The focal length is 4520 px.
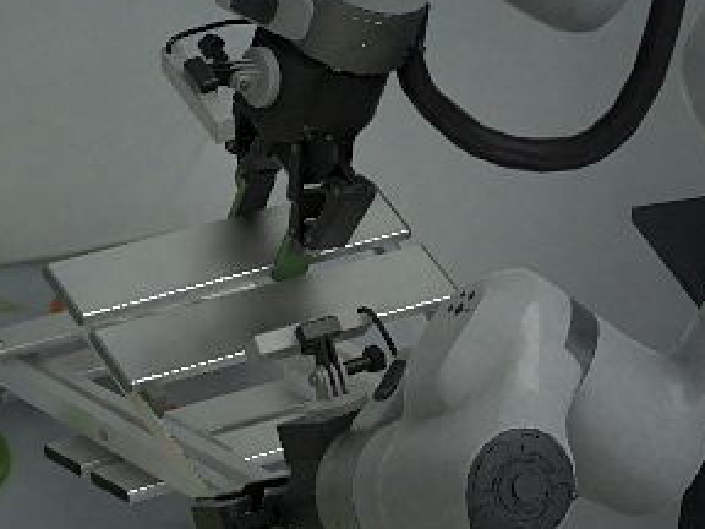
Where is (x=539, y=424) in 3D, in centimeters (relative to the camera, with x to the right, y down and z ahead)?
(10.7, 9.2, 259.0)

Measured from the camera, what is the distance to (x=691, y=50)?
2606 millimetres

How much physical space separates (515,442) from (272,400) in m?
0.549

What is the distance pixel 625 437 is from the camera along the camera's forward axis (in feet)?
8.711

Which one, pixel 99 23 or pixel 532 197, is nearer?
pixel 99 23

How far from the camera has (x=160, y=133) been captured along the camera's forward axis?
333.1 centimetres

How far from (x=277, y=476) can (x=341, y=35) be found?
0.978ft

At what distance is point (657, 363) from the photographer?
268.3 centimetres

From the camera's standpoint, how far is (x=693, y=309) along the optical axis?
3.640 meters

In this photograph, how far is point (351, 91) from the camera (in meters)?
2.941

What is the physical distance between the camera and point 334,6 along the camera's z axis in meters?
2.899

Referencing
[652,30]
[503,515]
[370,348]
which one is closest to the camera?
[503,515]

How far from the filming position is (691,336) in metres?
2.689

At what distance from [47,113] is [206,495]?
0.508 metres

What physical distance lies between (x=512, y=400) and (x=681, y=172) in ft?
3.219

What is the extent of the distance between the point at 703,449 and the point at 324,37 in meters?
0.412

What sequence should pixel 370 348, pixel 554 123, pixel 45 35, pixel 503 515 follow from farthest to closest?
1. pixel 554 123
2. pixel 45 35
3. pixel 370 348
4. pixel 503 515

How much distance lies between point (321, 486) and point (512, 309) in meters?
0.172

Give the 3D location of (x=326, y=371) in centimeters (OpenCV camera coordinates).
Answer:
(-1.6, 6.5, 275.1)

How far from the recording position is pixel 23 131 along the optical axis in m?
3.281

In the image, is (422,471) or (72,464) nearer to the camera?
(422,471)

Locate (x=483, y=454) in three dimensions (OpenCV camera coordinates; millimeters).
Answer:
(75, 108, 2575)
